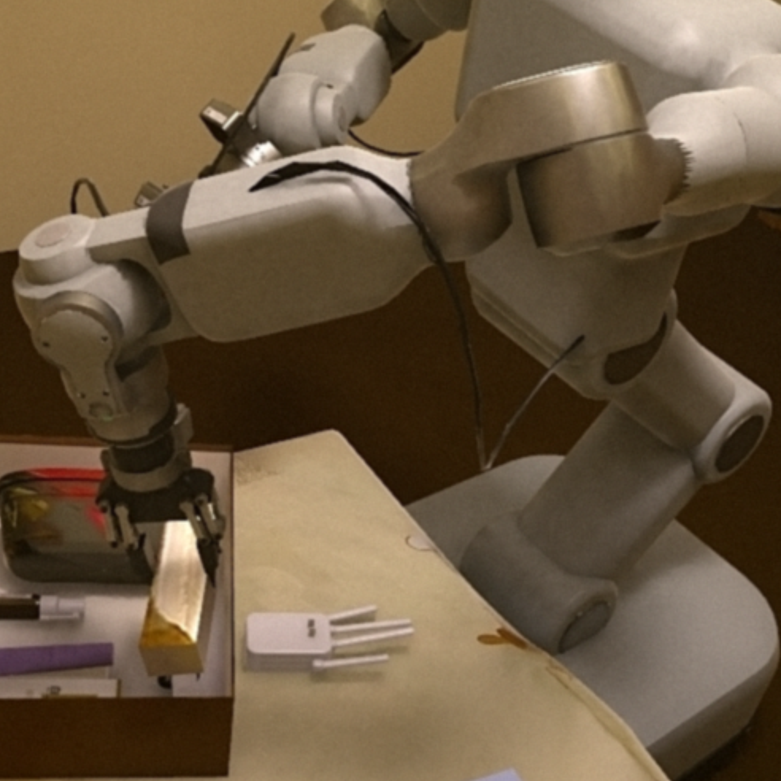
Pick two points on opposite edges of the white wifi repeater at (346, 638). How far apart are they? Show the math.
Physical size: about 17.4 cm
Endpoints: (244, 645), (414, 634)
Size in the image = sqrt((414 - 244)^2 + (645 - 634)^2) = 170 px
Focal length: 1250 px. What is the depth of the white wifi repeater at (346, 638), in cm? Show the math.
Distance from the camera = focal length * physical size / size in the image = 1250 * 17.4 / 170 = 127.9 cm
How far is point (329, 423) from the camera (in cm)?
245.4
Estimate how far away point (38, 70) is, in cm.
242.5
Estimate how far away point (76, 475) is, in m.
1.23
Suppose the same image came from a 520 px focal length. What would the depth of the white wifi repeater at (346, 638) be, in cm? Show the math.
Distance from the camera = focal length * physical size / size in the image = 520 * 17.4 / 170 = 53.2 cm
